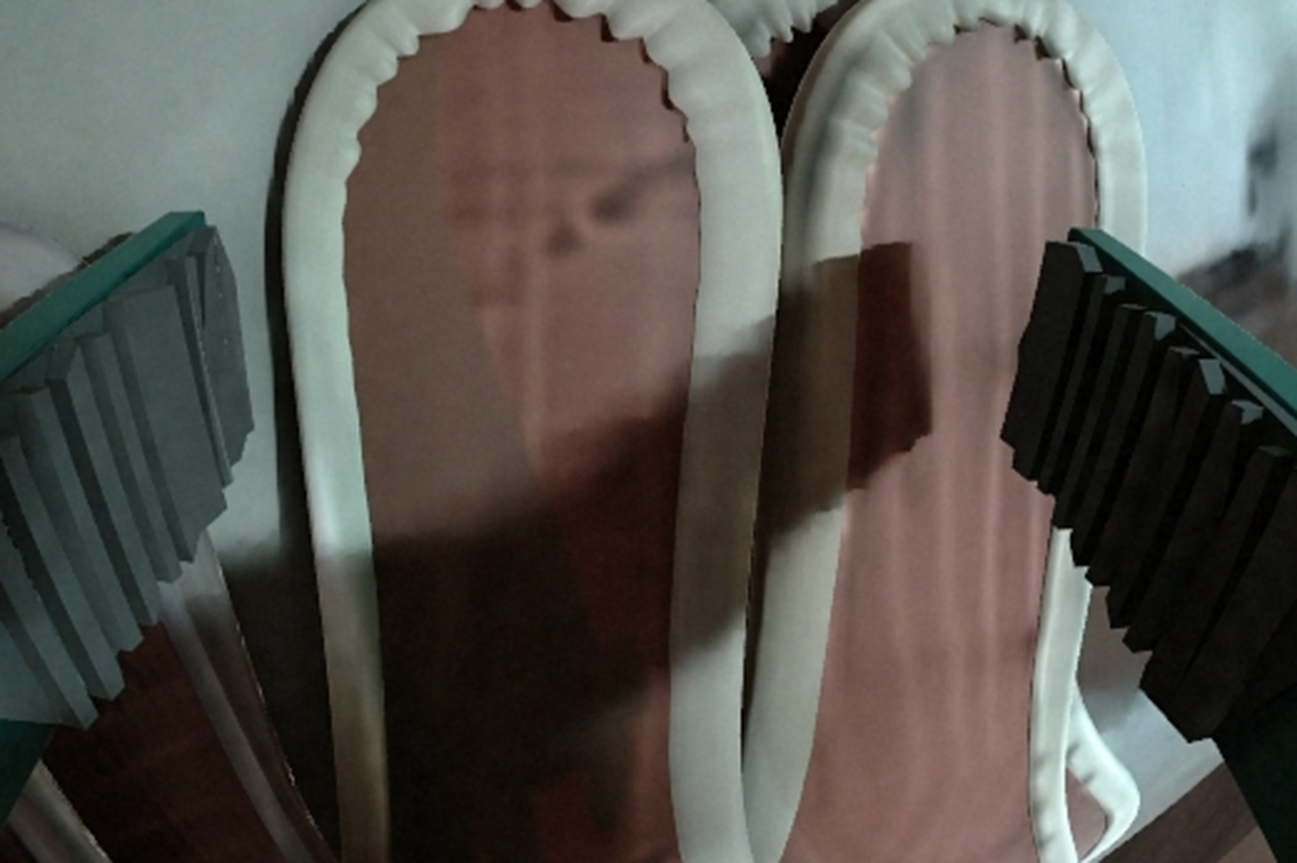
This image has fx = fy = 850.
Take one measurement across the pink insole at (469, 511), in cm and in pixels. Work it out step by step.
Actual size ≈ 5.3 cm
Edges: (309, 524), (757, 488)
Size in pixels = √((757 − 309)² + (524 − 488)²) = 449 px
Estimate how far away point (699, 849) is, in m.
0.095
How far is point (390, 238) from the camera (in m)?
0.090
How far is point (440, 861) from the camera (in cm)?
9.8
